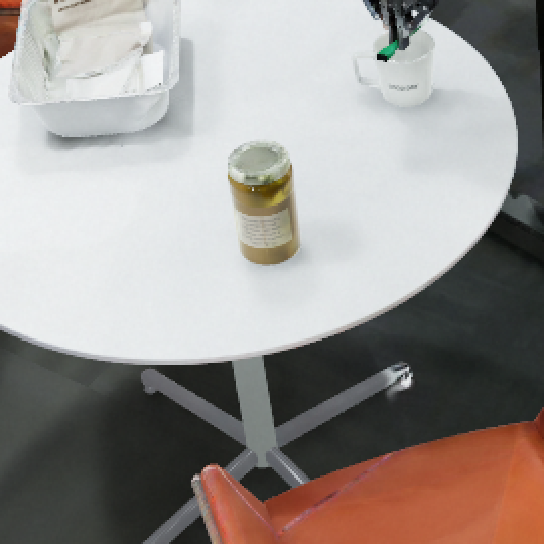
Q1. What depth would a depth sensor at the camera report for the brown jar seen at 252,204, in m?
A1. 2.43m

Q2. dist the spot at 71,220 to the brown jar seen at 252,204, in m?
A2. 0.33m

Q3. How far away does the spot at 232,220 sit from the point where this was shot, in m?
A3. 2.59m

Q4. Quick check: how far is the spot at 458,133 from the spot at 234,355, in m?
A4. 0.54m

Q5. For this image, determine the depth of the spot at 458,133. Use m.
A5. 2.69m

